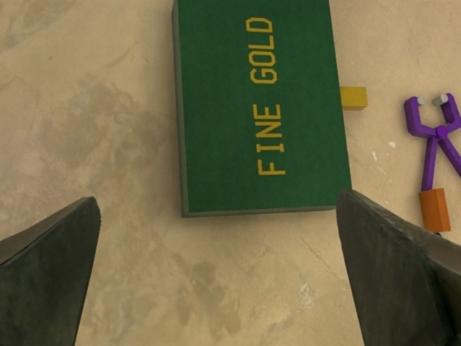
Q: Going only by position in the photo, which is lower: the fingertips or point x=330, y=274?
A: point x=330, y=274
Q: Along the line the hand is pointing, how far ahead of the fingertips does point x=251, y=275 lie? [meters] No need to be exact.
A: 0.05 m
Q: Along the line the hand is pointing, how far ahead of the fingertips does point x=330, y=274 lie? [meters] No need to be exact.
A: 0.06 m
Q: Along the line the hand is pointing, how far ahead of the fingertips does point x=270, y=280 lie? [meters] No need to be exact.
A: 0.05 m
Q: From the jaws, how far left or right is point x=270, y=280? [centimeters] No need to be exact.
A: right 4 cm
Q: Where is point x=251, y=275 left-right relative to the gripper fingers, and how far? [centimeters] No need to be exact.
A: right 2 cm
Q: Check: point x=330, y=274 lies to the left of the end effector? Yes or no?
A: no
